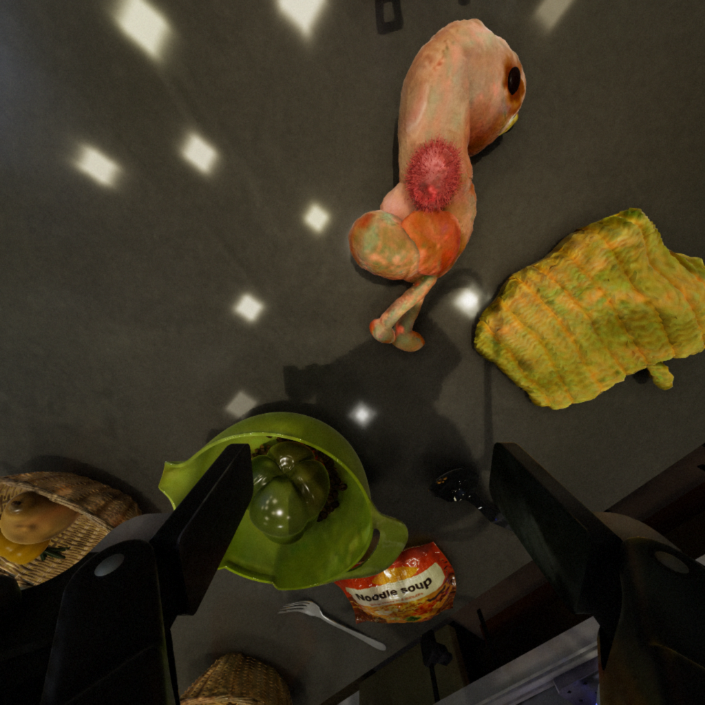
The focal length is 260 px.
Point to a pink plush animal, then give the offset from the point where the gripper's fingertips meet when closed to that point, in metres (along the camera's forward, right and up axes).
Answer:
[440, 111], offset (0.068, 0.052, 0.199)

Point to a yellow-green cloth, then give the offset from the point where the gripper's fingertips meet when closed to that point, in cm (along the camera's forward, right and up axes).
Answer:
(595, 284), offset (11.8, 20.3, 9.7)

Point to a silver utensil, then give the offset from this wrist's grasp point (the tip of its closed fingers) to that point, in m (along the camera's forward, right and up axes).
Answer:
(309,608), offset (0.300, -0.074, -0.363)

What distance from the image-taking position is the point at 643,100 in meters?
0.217

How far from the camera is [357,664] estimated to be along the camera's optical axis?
444mm

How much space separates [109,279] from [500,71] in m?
0.388

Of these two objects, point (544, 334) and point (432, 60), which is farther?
point (544, 334)

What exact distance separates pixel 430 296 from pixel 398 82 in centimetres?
18.2

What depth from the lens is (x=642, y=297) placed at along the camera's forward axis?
21.7cm

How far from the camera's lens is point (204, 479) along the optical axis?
0.231 feet

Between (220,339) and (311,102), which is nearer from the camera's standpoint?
(311,102)

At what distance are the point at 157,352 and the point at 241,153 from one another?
8.97 inches

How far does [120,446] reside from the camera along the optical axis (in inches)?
13.24

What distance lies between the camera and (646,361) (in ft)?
0.784

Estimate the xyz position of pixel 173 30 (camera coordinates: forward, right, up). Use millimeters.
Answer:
(216, -149, 269)

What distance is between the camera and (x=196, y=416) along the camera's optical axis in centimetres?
31.9

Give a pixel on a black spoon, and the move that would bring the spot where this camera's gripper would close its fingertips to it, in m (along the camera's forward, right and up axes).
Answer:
[458,486], offset (0.224, 0.127, -0.132)

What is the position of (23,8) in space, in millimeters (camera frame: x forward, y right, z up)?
(216, -275, 287)

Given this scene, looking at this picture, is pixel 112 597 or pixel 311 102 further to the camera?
pixel 311 102

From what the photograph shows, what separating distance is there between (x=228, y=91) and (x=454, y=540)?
1.852ft

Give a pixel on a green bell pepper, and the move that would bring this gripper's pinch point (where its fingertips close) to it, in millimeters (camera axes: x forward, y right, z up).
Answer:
(282, 514), offset (126, -69, -107)

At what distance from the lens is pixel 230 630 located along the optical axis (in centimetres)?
43.2
